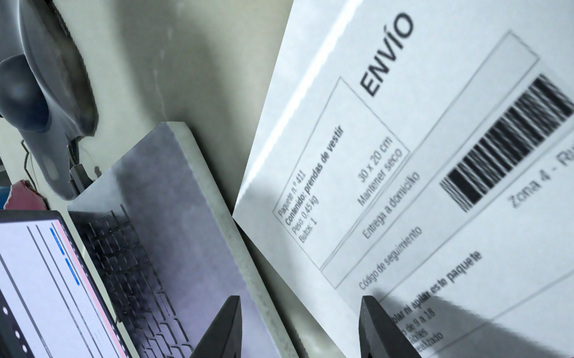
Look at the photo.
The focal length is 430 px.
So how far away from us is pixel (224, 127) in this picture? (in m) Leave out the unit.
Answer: 0.199
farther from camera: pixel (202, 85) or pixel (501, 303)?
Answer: pixel (202, 85)
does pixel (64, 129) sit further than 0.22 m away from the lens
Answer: Yep
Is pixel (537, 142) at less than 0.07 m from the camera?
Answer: Nope
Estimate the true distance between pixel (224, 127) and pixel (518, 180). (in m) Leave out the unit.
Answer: 0.130
